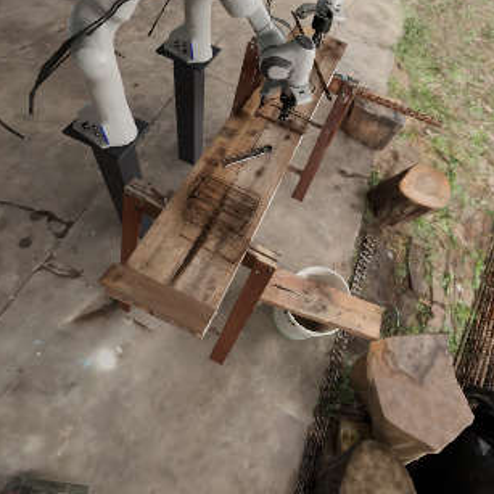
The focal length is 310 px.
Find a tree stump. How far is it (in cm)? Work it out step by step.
Pixel: (411, 200)
Opposite edges: (397, 174), (419, 217)
Apparent size = sqrt((419 - 397)^2 + (217 - 174)^2) = 48 px
Actual size: about 29.9 cm
Depth = focal length * actual size / apparent size = 310 * 29.9 / 48 = 193.1 cm
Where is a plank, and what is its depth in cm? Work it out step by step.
Pixel: (364, 319)
Opposite edges: (317, 321), (330, 288)
Apparent size = sqrt((330 - 317)^2 + (321 - 288)^2) = 35 px
Actual size: about 15.8 cm
Depth = focal length * actual size / apparent size = 310 * 15.8 / 35 = 139.9 cm
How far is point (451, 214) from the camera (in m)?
2.283
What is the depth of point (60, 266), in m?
1.650
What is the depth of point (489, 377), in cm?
172.4
